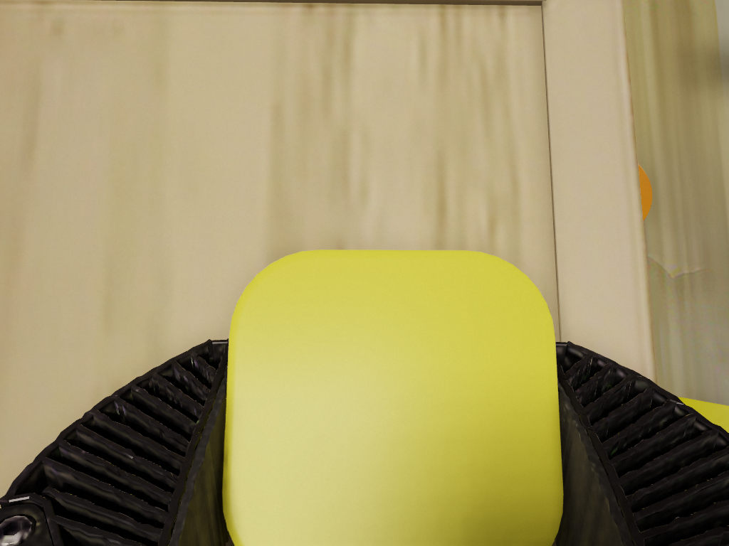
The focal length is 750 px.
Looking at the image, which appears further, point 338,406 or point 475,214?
point 475,214

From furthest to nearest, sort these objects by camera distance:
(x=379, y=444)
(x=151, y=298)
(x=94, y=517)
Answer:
(x=151, y=298)
(x=379, y=444)
(x=94, y=517)

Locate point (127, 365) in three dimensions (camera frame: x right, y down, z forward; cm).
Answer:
(-5.2, 2.0, 16.5)

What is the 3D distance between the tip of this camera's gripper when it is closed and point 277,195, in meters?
0.055

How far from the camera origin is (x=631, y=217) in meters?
0.170

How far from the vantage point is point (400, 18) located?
18.4 cm

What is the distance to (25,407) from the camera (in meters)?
0.162

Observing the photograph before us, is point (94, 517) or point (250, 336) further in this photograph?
point (250, 336)

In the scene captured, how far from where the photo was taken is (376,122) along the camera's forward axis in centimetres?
17.8

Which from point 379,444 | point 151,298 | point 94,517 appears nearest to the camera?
point 94,517

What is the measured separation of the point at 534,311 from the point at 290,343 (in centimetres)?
4.1

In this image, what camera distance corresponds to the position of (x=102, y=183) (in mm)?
174

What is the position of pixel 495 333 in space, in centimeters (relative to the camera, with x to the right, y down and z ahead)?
(2.2, 1.0, 12.5)

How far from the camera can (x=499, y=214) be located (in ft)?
0.567

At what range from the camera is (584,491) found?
11.2 cm

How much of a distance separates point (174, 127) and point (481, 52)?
7.7 cm

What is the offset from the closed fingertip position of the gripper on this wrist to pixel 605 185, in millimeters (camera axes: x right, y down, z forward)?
(51, -42, 27)

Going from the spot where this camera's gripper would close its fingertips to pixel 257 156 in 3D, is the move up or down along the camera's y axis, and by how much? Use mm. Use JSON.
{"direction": "up", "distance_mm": 50}

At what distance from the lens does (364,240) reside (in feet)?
0.563

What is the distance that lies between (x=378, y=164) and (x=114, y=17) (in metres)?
0.075

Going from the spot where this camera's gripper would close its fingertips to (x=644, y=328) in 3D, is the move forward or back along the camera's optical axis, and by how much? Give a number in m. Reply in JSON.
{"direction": "forward", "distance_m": 0.020}

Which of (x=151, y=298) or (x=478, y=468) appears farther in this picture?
(x=151, y=298)

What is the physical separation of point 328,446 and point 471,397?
2.5 cm

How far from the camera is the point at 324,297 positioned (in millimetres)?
126

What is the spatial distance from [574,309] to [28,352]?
12.1cm

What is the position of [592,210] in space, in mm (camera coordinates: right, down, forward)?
(52, -14, 171)

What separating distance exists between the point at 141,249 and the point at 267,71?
0.172ft
